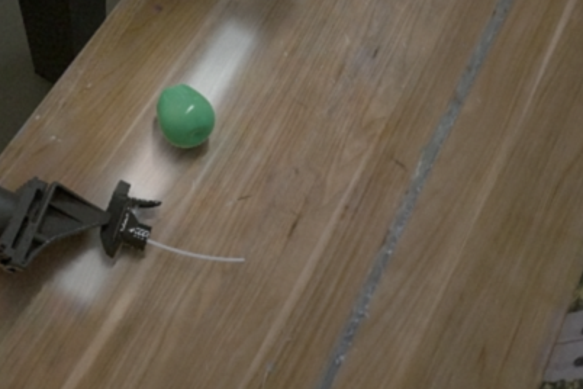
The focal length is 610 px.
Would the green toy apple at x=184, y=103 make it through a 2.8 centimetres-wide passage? No.
